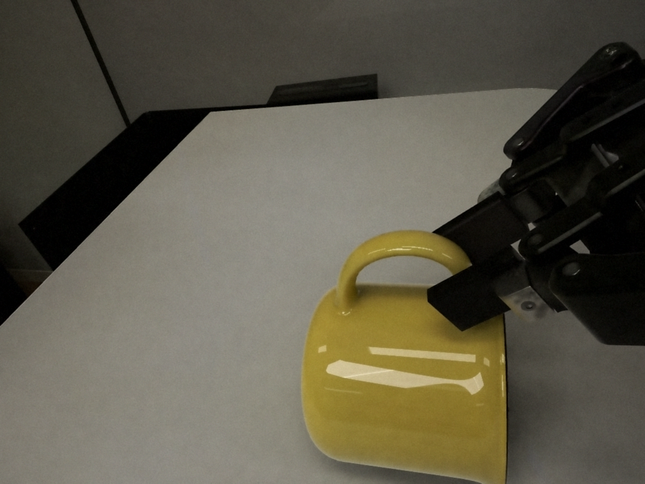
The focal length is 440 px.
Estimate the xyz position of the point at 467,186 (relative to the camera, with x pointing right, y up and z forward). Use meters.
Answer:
(0.141, 0.053, 0.424)

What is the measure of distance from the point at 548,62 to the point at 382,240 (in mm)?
830

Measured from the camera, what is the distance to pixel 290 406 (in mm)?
266

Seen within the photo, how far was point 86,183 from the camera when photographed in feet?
2.899

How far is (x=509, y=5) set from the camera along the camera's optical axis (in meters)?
0.783

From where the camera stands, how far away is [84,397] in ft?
0.968

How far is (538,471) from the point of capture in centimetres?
21.6

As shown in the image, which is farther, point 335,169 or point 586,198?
point 335,169

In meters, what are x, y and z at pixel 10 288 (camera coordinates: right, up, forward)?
(-1.075, -0.162, 1.506)

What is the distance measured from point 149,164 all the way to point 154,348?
2.807 ft

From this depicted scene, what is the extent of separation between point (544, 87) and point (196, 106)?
0.765 m

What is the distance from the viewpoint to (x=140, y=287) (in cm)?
37.8

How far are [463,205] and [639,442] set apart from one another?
22.8 centimetres

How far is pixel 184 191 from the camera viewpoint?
0.506 m

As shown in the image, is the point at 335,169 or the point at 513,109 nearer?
the point at 335,169

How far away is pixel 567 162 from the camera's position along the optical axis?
0.503 feet

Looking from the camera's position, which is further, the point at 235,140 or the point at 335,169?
the point at 235,140

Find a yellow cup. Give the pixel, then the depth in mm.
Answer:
[396, 408], 177 mm
